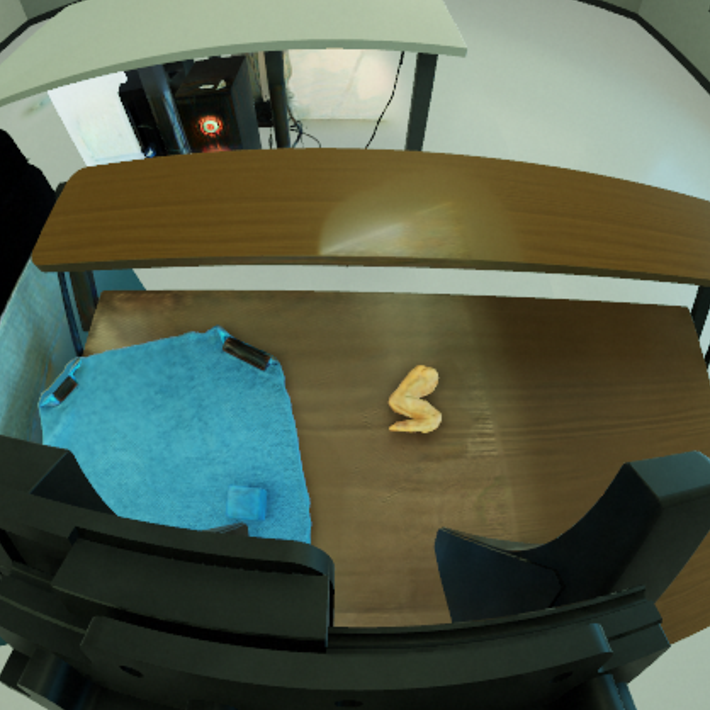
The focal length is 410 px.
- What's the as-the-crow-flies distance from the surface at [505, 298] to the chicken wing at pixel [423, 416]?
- 0.177 m.
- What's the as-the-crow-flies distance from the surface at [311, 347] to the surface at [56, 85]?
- 1.015 m.
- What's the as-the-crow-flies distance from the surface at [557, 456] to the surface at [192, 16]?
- 1.258 m.
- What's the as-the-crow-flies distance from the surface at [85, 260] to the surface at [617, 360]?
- 0.567 m.
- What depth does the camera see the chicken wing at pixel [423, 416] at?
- 0.376 m.
